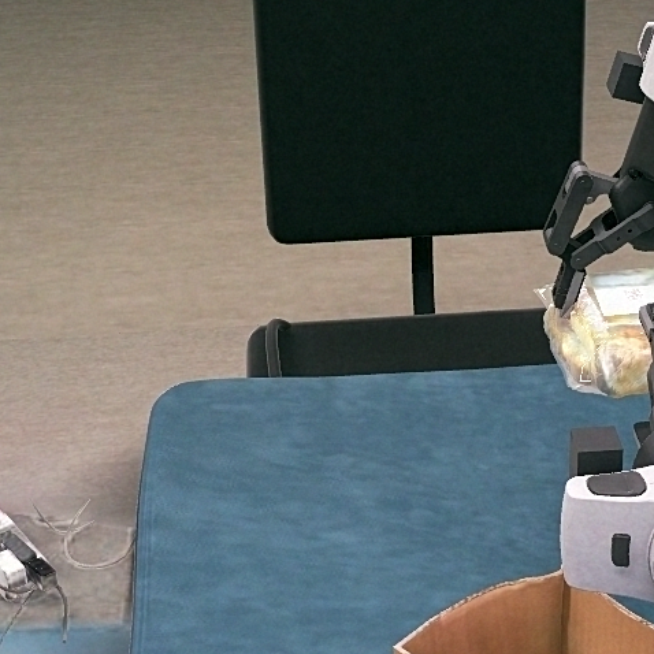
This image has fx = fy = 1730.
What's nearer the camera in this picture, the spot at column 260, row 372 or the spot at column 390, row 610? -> the spot at column 390, row 610
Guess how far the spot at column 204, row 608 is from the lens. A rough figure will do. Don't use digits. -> one hundred thirty-six centimetres
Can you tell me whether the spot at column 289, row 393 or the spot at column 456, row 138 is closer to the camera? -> the spot at column 289, row 393
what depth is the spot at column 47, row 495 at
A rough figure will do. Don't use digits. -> two hundred ninety centimetres
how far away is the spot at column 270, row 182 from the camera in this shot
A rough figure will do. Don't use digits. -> two hundred thirty-five centimetres
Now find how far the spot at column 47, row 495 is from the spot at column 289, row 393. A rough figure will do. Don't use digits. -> one hundred thirty-three centimetres
